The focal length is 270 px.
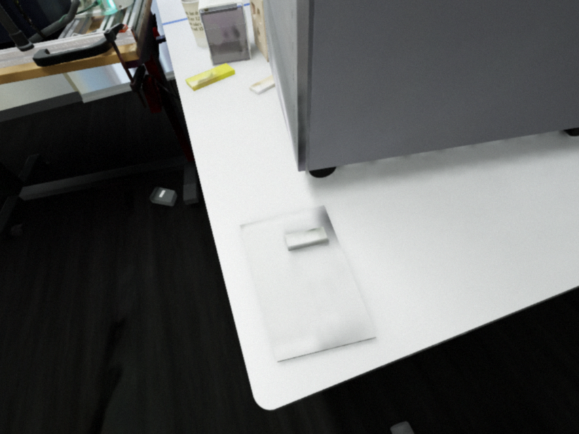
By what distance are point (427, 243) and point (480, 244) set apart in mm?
69

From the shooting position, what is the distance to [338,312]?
1.123ft

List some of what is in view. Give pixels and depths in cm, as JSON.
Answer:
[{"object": "yellow block", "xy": [202, 82], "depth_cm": 68.4}, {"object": "white container", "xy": [231, 38], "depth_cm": 70.6}, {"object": "small block", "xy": [313, 234], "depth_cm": 39.1}]

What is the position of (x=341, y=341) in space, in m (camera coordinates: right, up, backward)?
(0.059, -0.147, -0.323)

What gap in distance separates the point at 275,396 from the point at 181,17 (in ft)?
4.20

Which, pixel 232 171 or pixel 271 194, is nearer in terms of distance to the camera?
pixel 271 194

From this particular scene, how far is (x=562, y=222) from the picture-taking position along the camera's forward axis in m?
0.42

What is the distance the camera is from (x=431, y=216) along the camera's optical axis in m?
0.43

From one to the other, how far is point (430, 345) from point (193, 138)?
548 millimetres

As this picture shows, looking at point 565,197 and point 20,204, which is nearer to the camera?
point 565,197

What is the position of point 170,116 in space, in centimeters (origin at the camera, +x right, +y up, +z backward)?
(-59.2, 49.2, -126.9)

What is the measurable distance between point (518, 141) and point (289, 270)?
0.48 m

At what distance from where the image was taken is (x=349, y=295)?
35.5 centimetres

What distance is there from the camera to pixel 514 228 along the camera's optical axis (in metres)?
0.42

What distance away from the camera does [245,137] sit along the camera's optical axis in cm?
56.5

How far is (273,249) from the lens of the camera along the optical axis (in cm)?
39.7

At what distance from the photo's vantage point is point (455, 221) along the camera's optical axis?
16.81 inches
